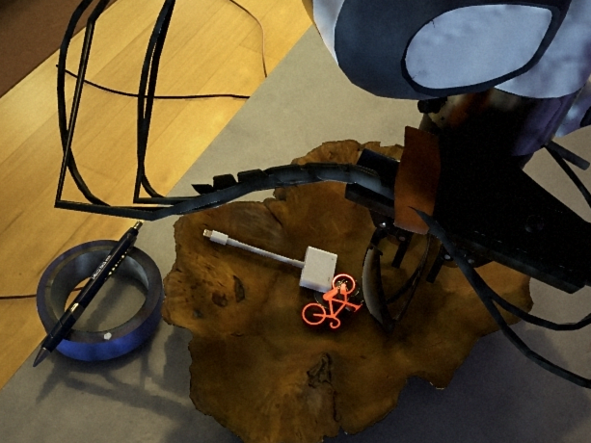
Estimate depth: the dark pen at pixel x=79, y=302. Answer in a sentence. It's about 19.4 inches away.
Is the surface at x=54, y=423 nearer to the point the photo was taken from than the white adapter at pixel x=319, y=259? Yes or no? Yes.
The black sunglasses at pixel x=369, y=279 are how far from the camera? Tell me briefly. Roughly 20.5 inches from the viewpoint.
